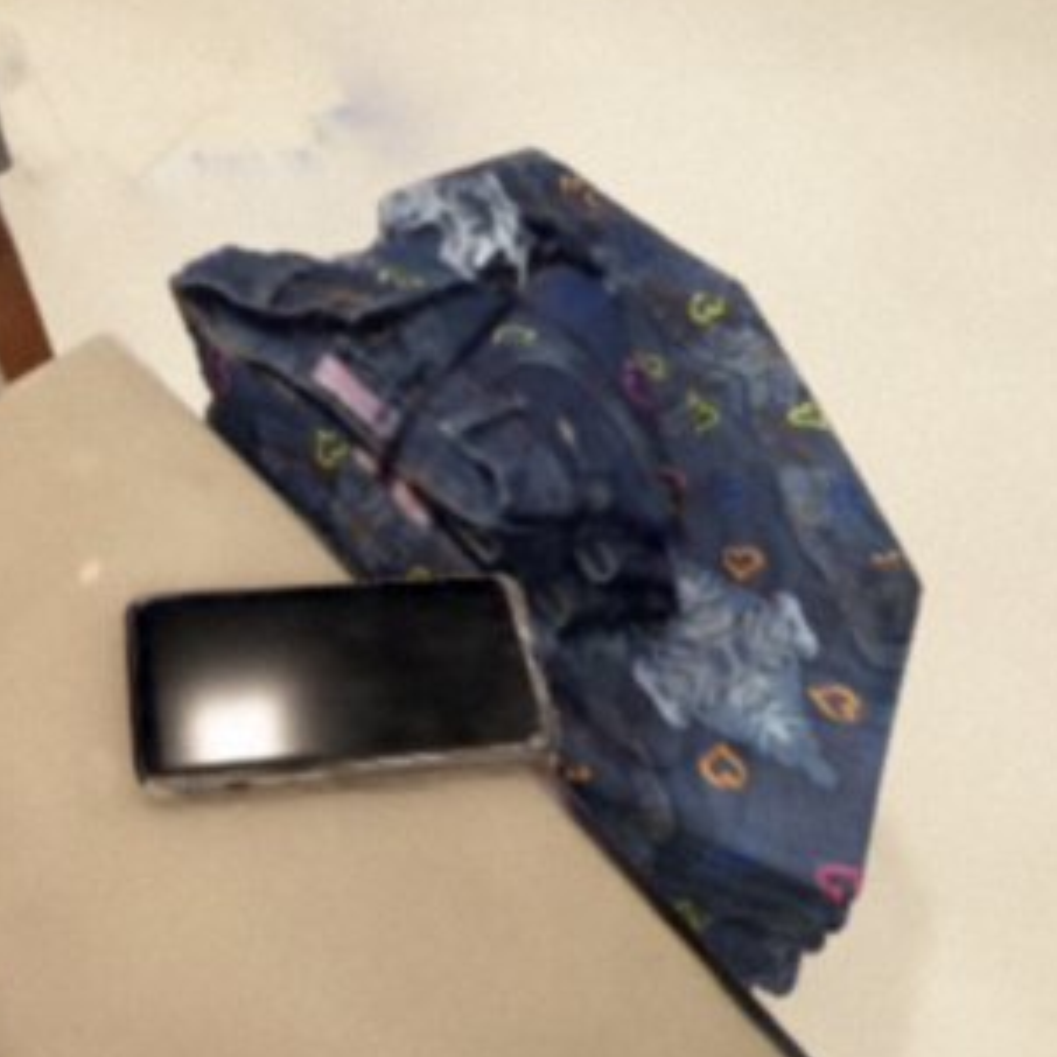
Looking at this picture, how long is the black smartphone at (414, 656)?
15.5 cm
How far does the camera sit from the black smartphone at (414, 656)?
40.2 cm
